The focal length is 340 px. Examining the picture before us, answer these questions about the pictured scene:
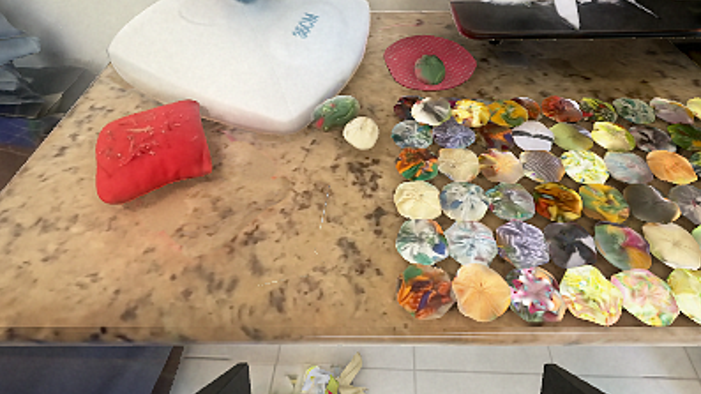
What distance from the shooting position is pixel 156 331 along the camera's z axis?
0.736ft

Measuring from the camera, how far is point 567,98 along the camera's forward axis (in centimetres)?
31.6

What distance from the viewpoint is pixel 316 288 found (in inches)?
9.06

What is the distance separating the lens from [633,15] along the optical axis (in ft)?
0.923

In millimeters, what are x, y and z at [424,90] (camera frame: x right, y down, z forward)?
(78, -110, 334)

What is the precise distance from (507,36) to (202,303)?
31.3cm

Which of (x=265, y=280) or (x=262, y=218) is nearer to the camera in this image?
(x=265, y=280)

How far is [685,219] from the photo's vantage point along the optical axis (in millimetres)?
235

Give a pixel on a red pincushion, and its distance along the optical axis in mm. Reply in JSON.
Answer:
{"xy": [175, 145], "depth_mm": 278}

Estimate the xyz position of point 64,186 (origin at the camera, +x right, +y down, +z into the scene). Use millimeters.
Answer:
(-231, -11, 295)

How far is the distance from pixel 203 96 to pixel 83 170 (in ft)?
0.378

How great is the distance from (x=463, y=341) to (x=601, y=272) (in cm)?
10.7

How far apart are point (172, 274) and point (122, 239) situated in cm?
5.3

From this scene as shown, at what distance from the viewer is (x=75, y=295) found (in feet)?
0.792

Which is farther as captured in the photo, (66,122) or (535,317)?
(66,122)

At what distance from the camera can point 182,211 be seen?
273 mm

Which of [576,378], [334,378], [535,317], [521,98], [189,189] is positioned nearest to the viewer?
[576,378]

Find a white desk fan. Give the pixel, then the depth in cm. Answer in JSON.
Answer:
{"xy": [255, 29], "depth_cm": 32.4}

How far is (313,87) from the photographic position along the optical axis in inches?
12.15
